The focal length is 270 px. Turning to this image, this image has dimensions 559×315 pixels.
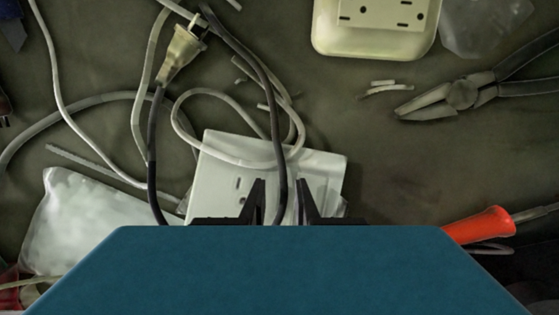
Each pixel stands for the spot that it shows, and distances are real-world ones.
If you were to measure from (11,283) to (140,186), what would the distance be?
0.125 m

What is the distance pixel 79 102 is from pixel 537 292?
1.301 ft

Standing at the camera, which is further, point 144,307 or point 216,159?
point 216,159

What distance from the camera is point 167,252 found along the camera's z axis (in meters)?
0.097

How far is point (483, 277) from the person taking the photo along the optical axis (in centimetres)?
8.5

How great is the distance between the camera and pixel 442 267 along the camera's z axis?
89 mm

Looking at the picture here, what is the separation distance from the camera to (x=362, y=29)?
0.629 feet

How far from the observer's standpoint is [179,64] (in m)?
0.216

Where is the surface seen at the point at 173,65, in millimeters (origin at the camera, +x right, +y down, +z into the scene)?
(-85, -75, 217)

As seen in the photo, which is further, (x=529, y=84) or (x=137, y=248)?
(x=529, y=84)

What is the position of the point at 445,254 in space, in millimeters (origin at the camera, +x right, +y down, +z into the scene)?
(57, 33, 95)

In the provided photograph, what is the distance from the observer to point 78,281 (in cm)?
8.4

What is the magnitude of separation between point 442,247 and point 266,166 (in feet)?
0.432

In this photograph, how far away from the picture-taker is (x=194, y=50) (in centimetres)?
21.1

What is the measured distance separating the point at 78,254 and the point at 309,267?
0.266 metres

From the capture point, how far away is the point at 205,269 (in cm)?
8.9

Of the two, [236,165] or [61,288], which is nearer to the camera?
[61,288]
